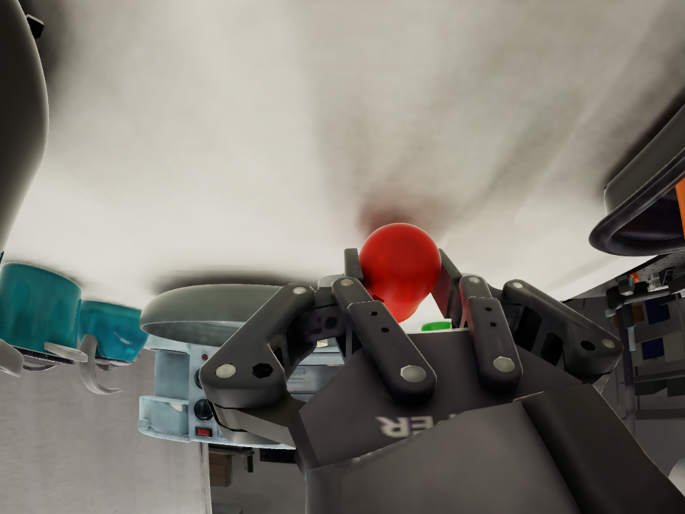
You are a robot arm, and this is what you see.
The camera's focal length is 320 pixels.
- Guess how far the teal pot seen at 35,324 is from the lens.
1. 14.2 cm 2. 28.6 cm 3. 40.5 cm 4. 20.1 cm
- 4
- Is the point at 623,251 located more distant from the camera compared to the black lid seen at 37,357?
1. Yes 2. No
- 2
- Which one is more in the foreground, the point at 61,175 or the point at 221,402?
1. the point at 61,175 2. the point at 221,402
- 2
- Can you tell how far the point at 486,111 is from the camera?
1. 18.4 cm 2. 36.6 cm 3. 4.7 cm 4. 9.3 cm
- 4
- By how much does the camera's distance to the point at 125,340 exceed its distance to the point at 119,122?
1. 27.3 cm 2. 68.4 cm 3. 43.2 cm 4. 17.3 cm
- 1
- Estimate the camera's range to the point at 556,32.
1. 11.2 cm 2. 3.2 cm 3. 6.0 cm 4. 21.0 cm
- 3
